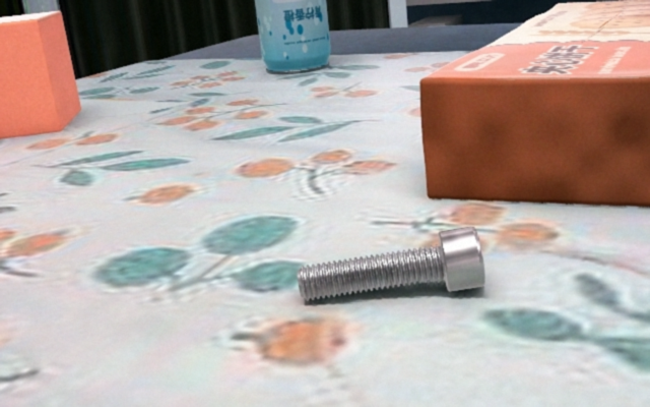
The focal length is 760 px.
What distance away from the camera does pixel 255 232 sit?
0.890 feet

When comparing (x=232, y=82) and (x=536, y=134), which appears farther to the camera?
(x=232, y=82)

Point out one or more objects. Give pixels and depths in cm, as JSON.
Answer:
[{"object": "small silver bolt", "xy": [456, 264], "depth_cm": 20.3}]

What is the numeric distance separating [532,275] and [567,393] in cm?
5.9

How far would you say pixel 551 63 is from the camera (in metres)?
0.277

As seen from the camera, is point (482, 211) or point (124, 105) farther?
point (124, 105)

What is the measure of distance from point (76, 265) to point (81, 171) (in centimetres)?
12.8

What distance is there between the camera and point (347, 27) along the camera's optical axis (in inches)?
43.53

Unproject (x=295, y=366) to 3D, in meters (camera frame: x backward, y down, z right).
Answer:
(-0.182, 0.039, -0.007)

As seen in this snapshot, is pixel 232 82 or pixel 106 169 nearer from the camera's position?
pixel 106 169

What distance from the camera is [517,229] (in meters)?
0.250

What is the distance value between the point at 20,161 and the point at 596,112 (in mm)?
298

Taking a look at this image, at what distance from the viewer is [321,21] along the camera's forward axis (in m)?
0.590

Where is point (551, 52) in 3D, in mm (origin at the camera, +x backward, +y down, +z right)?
(-300, -59, 89)

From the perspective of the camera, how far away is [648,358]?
0.559 ft

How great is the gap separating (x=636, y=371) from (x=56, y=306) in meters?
0.160

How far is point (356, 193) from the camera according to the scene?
30.1 cm

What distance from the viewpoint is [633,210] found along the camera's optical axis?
255mm
